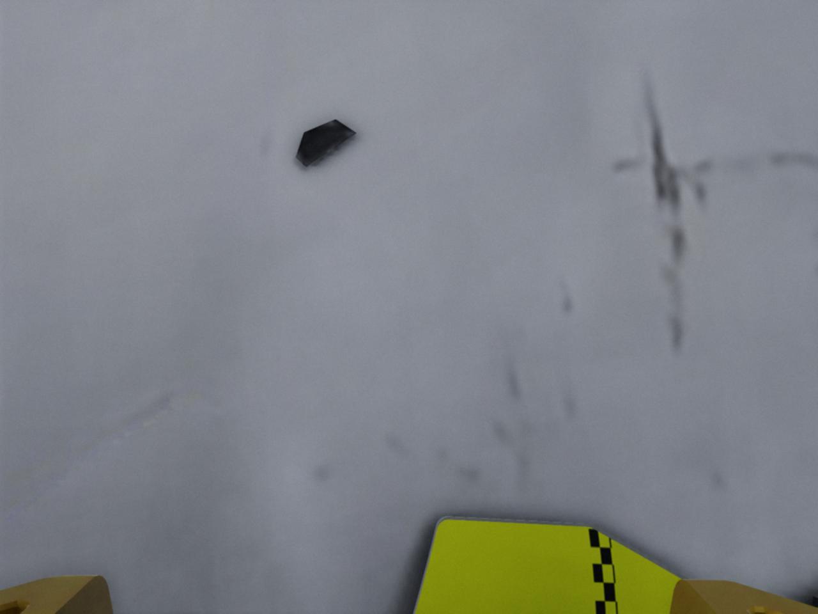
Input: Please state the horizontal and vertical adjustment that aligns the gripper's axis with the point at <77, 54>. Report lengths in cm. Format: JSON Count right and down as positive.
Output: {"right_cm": -5.2, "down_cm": -4.9}
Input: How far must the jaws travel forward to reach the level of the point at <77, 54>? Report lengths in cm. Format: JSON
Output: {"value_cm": 7.2}
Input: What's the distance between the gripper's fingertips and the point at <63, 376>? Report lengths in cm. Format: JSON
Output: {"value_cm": 6.7}
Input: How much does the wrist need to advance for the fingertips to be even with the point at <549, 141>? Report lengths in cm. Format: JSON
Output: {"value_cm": 6.5}
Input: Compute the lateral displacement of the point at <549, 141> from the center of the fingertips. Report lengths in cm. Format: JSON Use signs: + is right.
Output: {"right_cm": 2.5}
